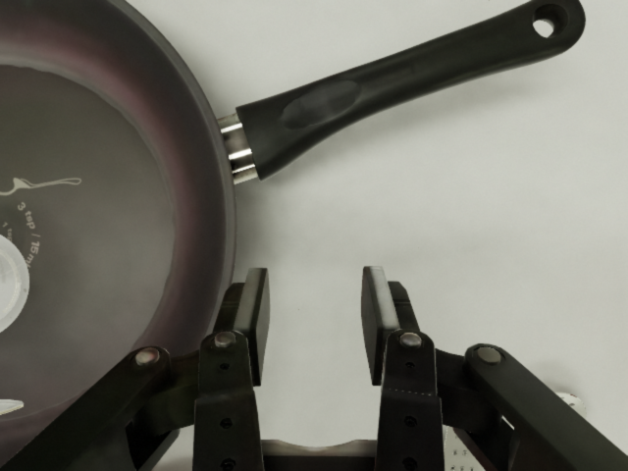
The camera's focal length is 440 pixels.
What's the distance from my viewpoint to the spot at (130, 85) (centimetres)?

About 27.6 cm.

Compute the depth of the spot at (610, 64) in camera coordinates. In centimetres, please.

I'd estimate 31.5 cm.

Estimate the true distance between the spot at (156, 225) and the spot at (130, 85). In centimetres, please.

8.9 cm

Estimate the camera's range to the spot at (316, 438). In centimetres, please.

Close to 27.8 cm.

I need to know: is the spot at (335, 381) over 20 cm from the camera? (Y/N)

Y

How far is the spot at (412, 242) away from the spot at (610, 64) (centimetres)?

19.7 cm or so.

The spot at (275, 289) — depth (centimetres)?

Somewhere near 28.5 cm.

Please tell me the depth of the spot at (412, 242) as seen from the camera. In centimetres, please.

Roughly 29.4 cm from the viewpoint.

